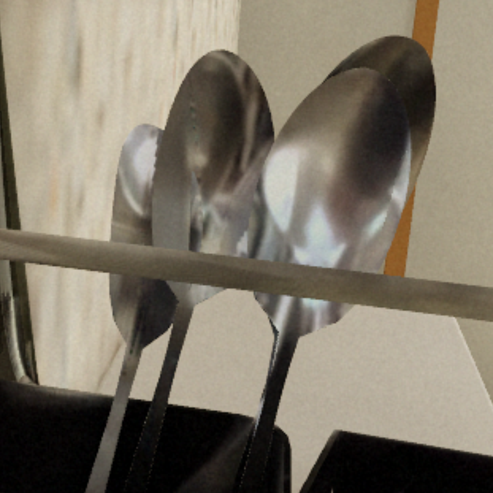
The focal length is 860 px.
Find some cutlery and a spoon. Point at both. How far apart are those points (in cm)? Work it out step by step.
Cutlery: pixel (332, 181), depth ≈ 25.5 cm
Spoon: pixel (140, 313), depth ≈ 27.3 cm
Gap across the image ≈ 7.1 cm
Depth gap = 27.3 − 25.5 = 1.8 cm
Distance = √(gap across the image² + depth gap²) = √(7.1² + 1.8²) = 7.3 cm
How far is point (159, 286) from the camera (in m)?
0.276
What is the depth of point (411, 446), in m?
0.267
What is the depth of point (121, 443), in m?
0.269
